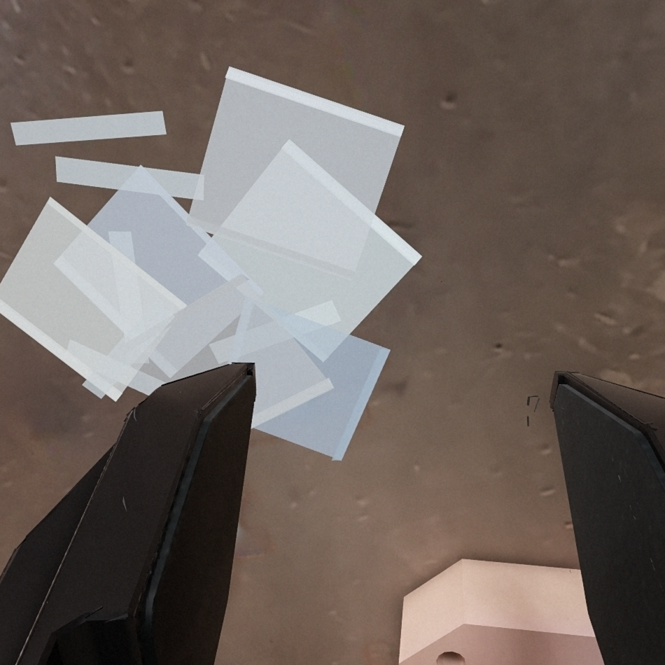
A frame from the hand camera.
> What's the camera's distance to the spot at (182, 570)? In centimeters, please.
Maybe 6.6 centimeters.
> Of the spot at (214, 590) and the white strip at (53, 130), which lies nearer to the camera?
The nearer one is the spot at (214, 590).
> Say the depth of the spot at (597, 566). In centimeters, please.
8.6 centimeters from the camera.
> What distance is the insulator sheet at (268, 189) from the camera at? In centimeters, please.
I'd say 15.3 centimeters.
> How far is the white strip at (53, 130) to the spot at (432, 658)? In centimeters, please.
It comes to 14.3 centimeters.
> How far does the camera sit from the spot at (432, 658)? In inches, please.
That's 6.8 inches.
